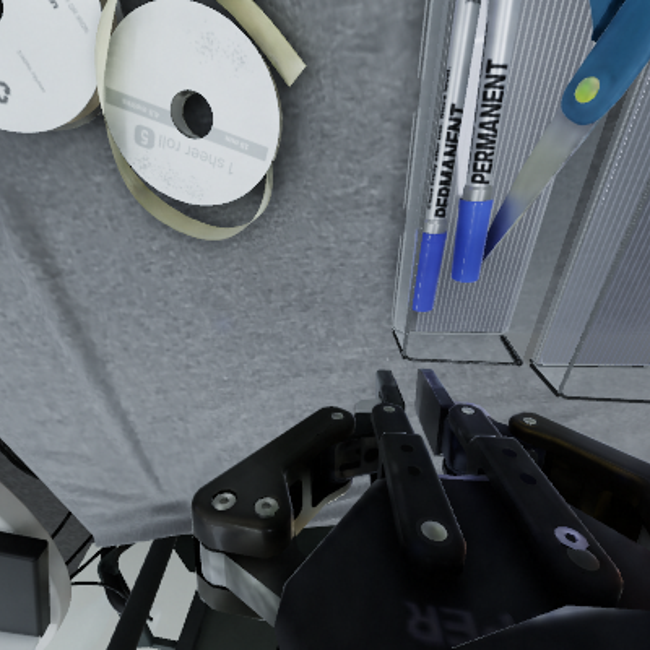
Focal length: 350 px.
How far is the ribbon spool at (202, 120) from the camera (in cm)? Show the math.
Actual span ≈ 8.3 cm
Endpoints: (107, 120), (282, 120)
Apparent span = 282 - 107 = 175 px
Distance = focal length * actual span / apparent span = 350 * 8.3 / 175 = 16.6 cm
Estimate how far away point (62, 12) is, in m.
0.148
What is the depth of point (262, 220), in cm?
21.1
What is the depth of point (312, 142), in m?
0.186
